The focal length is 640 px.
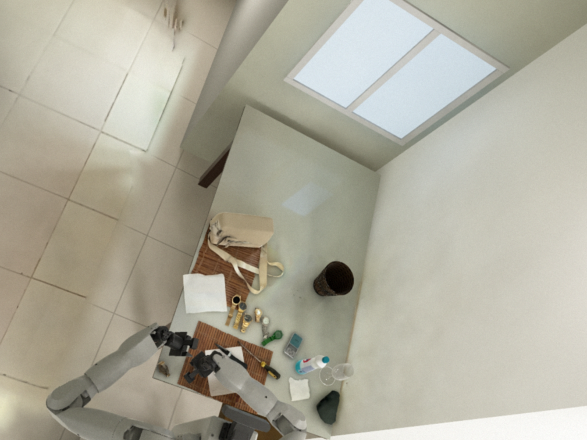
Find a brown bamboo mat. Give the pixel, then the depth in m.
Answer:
(211, 263), 3.156 m

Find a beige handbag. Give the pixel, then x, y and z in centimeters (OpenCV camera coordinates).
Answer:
(231, 235), at (-30.1, 7.4, 310.8)

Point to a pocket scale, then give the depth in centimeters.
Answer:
(293,343), 319.8 centimeters

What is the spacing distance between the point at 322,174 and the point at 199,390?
1.43 meters

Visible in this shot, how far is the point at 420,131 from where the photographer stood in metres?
3.55

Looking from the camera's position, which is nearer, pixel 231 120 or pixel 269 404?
pixel 269 404

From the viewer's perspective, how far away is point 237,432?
2139 mm

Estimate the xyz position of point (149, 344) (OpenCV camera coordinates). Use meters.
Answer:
(-0.569, 0.493, 2.512)

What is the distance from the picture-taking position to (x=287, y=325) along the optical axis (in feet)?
10.63

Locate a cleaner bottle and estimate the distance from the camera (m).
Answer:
(306, 367), 3.092 m

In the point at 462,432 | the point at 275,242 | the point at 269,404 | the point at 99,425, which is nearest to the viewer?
the point at 99,425

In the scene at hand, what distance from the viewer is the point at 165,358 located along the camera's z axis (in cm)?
288.8

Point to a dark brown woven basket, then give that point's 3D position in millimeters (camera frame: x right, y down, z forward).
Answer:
(331, 284), at (204, 348, 3434)

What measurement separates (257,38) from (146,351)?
172.0 cm

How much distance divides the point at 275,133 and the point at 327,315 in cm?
106.7

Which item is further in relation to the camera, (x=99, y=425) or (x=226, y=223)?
(x=226, y=223)

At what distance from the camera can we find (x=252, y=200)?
11.156 feet

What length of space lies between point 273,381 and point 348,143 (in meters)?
1.50

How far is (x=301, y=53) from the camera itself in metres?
3.25

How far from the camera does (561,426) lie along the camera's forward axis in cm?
215.4

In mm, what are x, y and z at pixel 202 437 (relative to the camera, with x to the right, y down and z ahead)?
(-314, 748, 2190)

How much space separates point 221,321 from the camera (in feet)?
10.10

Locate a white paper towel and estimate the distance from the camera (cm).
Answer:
(199, 285), 308.4 cm
